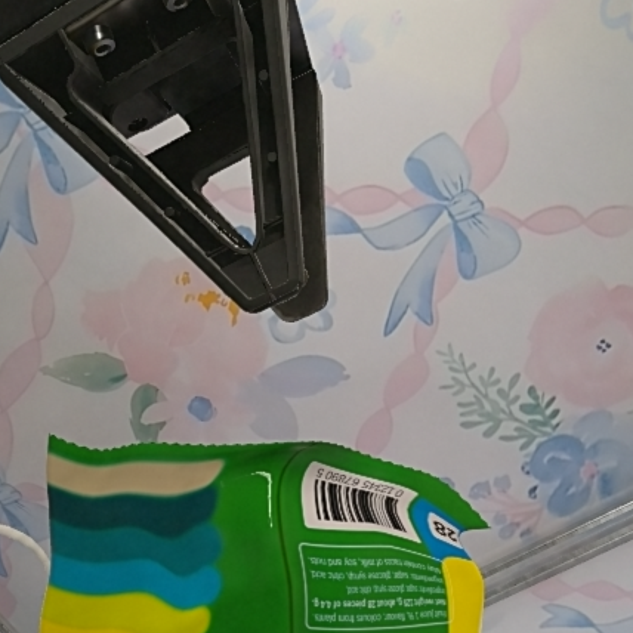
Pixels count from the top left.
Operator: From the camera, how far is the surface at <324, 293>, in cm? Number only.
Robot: 21.7
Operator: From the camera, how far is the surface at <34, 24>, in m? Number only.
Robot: 0.140
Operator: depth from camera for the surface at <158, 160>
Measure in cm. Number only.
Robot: 22.5
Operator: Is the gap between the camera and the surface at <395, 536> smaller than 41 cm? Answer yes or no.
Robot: Yes
